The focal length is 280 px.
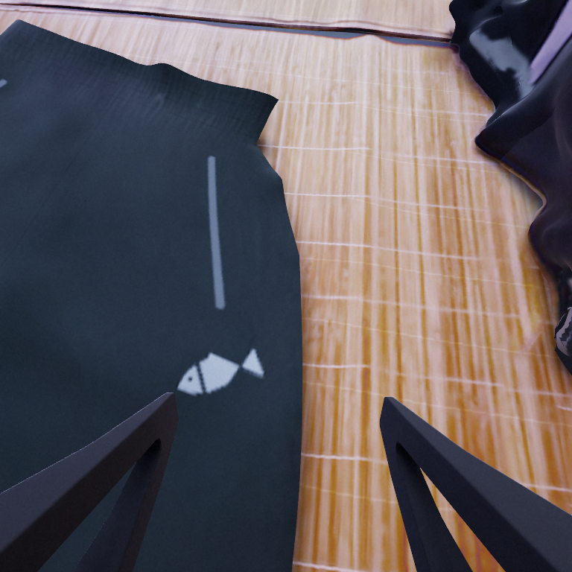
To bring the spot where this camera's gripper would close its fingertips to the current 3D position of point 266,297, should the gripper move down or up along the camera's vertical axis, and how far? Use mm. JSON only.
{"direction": "up", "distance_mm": 37}

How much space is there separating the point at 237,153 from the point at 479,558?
0.35m

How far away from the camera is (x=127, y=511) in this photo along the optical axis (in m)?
0.08

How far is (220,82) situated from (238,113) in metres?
0.07

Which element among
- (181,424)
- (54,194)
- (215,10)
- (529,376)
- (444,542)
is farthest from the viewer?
(215,10)

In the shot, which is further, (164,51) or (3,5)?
(3,5)

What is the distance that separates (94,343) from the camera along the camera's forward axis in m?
0.21

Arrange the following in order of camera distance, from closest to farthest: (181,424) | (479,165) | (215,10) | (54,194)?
(181,424)
(54,194)
(479,165)
(215,10)

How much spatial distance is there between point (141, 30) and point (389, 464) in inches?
18.93

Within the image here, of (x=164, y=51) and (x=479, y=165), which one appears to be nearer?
(x=479, y=165)

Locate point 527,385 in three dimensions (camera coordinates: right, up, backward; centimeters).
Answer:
(18.2, -7.5, -21.0)

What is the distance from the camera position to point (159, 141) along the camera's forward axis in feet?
0.88

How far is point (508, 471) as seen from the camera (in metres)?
0.19

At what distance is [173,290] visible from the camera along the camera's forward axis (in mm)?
222

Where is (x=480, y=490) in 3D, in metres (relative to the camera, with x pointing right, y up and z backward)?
(0.039, -0.041, -0.056)

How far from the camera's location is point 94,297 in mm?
222

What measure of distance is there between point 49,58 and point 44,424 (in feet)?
1.22

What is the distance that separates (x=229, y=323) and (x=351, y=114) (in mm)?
248

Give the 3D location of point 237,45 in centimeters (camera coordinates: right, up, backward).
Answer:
(-5.6, 27.8, -32.4)

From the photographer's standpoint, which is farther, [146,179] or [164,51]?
[164,51]

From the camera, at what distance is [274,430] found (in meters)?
0.18

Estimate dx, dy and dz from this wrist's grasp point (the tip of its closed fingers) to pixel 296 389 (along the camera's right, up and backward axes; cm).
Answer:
(0.9, -2.4, -8.4)

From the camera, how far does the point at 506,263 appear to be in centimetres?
24.3

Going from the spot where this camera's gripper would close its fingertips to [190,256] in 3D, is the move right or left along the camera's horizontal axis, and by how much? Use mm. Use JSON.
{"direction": "left", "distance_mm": 77}

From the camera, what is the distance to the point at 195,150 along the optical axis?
26.4 centimetres

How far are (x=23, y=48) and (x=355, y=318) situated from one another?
454 millimetres

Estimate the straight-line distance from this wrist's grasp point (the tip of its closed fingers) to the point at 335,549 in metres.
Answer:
0.14
